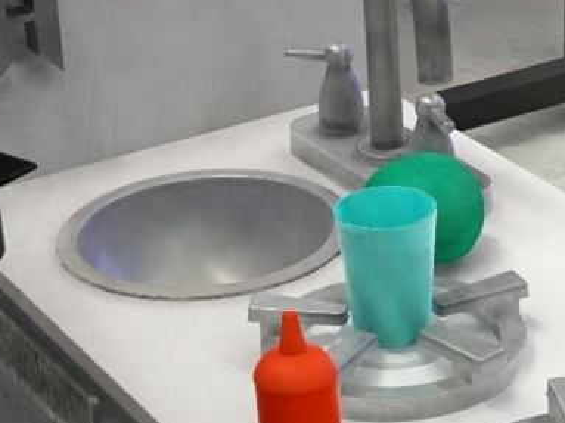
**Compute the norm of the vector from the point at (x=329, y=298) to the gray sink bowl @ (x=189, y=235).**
0.19 meters

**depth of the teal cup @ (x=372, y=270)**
1.07 meters

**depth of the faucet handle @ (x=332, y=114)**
1.33 meters

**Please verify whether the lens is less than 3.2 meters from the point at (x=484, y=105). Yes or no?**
Yes

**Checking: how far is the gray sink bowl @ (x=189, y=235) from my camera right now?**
1.33 meters

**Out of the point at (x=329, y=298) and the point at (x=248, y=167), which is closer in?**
The point at (x=329, y=298)

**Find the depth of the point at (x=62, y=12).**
1.31 meters

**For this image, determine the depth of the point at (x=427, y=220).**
1.07 meters

